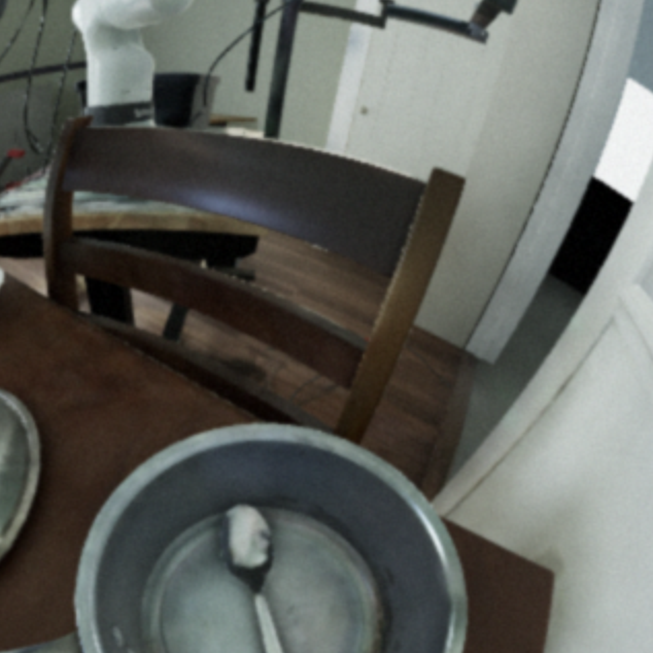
The chair at pixel <355, 204> vs the metal spoon at pixel <256, 553>: is the first one farther from the camera?
yes
Distance of the spot at pixel <132, 598> from the lens?
12.2 centimeters
the depth at the spot at pixel <649, 390>?
22.3 centimeters
Tell me the distance between the camera and the spot at pixel <394, 431>.
131.1 centimeters
Depth-wise, which is further back, the spot at pixel <126, 79> or the spot at pixel <64, 318>?
the spot at pixel <126, 79>
how far between the metal spoon at pixel <256, 553> and the chair at pixel <355, 204>
24.4 centimeters
How much distance lies between the spot at pixel <151, 186> and the spot at pixel <649, 390>, point to point?
47.9 centimeters
